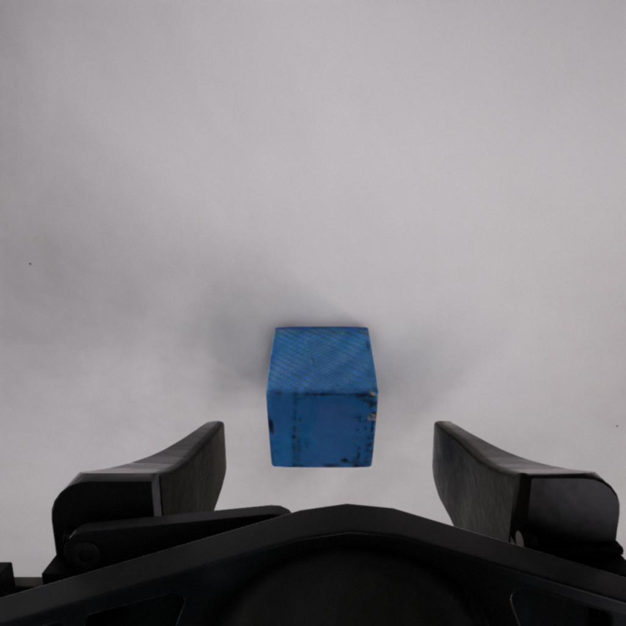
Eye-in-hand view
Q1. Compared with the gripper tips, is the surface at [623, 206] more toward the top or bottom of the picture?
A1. top

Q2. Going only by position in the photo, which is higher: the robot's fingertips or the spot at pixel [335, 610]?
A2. the robot's fingertips

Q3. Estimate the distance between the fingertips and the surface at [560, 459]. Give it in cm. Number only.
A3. 19.6

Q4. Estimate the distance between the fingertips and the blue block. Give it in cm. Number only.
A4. 2.9

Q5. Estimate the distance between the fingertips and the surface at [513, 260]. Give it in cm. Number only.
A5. 12.6

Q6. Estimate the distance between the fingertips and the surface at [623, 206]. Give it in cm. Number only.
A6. 16.8

